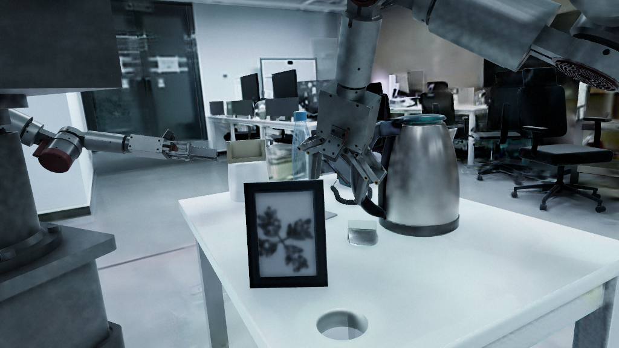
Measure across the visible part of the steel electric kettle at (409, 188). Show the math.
Actual size ≈ 22.1 cm
Edge pixels: (409, 115), (409, 236)
Size in the image = 236 - 115 = 121 px
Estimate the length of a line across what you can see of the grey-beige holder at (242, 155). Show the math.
Actual size ≈ 10.2 cm
Edge pixels: (226, 152), (265, 149)
Size in the image = √((265 - 226)² + (152 - 149)²) = 39 px
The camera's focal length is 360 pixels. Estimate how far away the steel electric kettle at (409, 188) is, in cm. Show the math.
Depth = focal length · actual size / size in the image = 360 · 22.1 / 121 = 65.8 cm
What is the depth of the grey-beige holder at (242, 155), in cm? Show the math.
Depth = focal length · actual size / size in the image = 360 · 10.2 / 39 = 94.2 cm
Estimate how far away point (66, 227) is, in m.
0.41
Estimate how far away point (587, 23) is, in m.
0.33
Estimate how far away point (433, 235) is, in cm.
65.6
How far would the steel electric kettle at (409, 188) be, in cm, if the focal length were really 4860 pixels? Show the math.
Depth = focal length · actual size / size in the image = 4860 · 22.1 / 121 = 887.7 cm
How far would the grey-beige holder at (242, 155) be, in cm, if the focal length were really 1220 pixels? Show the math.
Depth = focal length · actual size / size in the image = 1220 · 10.2 / 39 = 319.1 cm
